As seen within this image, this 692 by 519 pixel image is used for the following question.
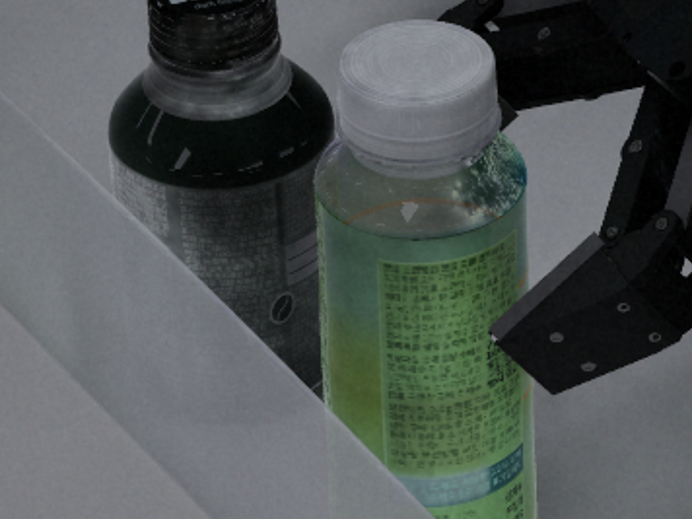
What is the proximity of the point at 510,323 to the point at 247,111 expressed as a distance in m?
0.158

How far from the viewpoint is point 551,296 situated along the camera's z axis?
950 mm

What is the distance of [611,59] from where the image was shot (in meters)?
1.003

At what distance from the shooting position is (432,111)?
94.3 centimetres

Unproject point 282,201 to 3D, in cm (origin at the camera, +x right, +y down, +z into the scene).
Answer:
(-1.8, -1.7, 109.1)

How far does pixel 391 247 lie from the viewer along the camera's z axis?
3.147ft

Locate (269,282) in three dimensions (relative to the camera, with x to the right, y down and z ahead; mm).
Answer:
(-22, 7, 1104)

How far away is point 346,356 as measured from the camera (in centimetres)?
98.9

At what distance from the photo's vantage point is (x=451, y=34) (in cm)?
96.7

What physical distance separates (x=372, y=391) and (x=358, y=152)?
6.9cm

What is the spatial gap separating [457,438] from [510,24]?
0.379 ft

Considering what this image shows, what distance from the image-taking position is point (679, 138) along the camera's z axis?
3.177 ft

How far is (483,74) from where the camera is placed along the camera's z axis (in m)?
0.951

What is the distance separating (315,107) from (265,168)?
2.8 centimetres

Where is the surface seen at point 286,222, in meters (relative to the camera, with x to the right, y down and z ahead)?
(-0.017, -0.011, 1.096)

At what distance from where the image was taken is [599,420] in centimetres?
112.9
